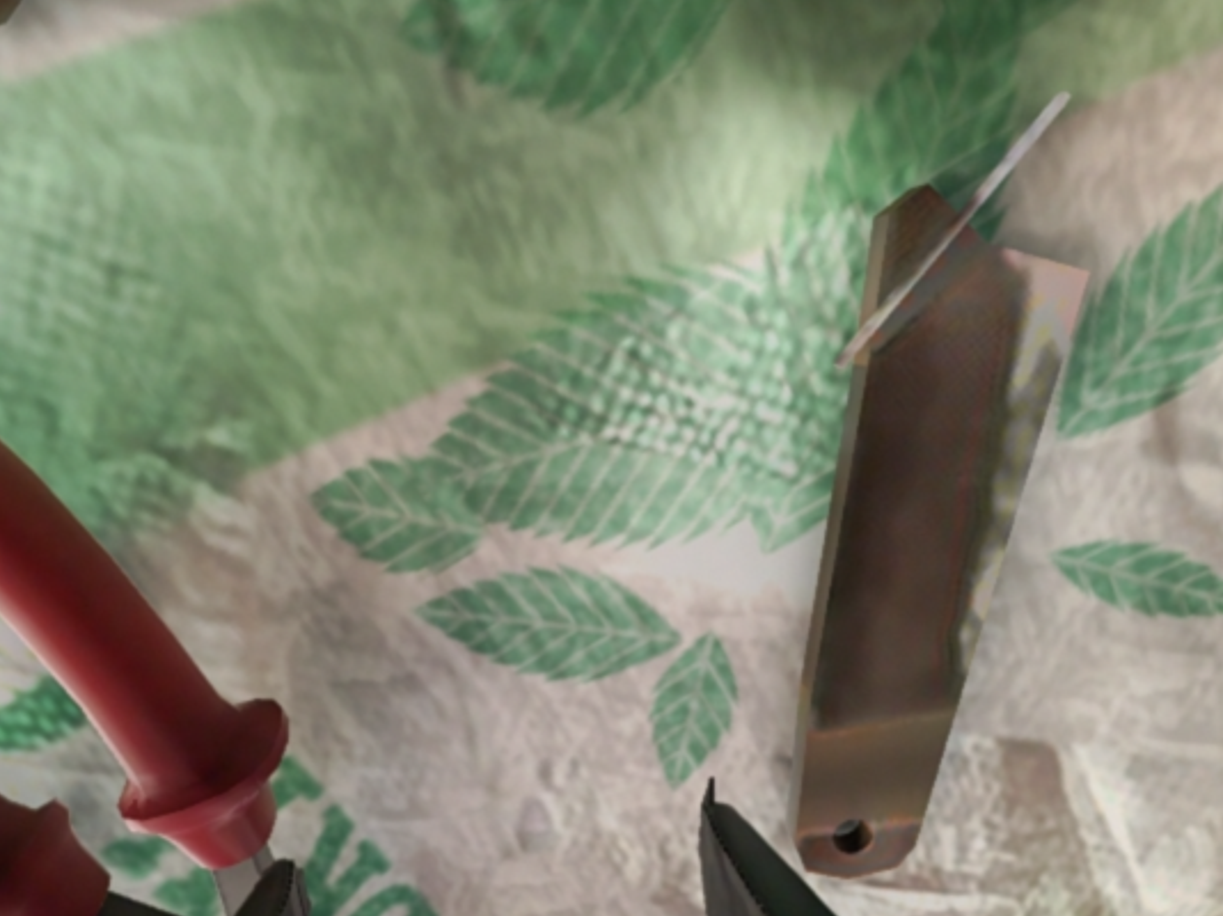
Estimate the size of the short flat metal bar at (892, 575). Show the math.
Actual size: about 13.0 cm
Opposite edges: (804, 870), (993, 245)
Size in pixels = sqrt((993 - 804)^2 + (870 - 245)^2) = 653 px
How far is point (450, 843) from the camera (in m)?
0.14
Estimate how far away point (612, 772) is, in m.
0.14
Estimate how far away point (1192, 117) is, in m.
0.11
